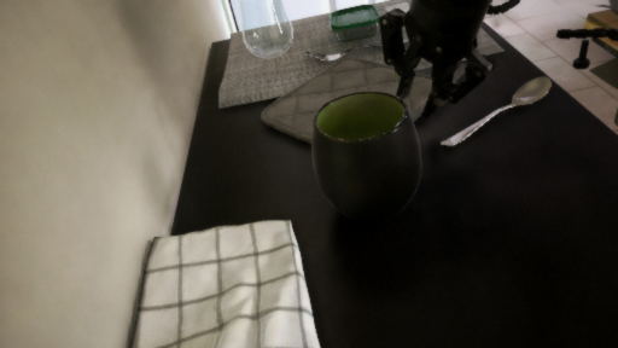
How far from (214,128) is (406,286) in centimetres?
39.1

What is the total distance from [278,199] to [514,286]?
0.839ft

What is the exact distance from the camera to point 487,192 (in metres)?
0.461

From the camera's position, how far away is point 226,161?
1.947 feet

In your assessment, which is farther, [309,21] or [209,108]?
[309,21]

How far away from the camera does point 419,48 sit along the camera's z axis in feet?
1.604

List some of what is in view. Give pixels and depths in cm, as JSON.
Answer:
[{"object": "green lidded container", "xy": [345, 35], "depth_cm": 79.9}, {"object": "black mug", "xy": [383, 155], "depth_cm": 38.8}, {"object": "glass cup", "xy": [277, 38], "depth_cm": 77.7}, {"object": "silver utensil", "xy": [538, 87], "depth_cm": 57.7}]

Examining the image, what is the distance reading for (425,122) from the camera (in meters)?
0.579

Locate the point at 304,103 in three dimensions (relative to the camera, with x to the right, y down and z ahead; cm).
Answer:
(-0.6, -10.2, 65.4)

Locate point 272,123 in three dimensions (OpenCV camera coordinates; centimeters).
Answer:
(-5.1, -6.9, 62.9)

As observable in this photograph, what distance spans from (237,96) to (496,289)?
1.614 ft

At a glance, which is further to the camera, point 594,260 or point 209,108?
point 209,108

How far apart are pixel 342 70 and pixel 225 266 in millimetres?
399

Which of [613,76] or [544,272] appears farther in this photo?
[613,76]

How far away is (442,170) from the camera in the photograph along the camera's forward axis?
50.0 centimetres

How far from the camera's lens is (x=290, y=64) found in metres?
0.791

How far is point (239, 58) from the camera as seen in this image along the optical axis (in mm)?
855

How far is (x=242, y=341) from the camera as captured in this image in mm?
348
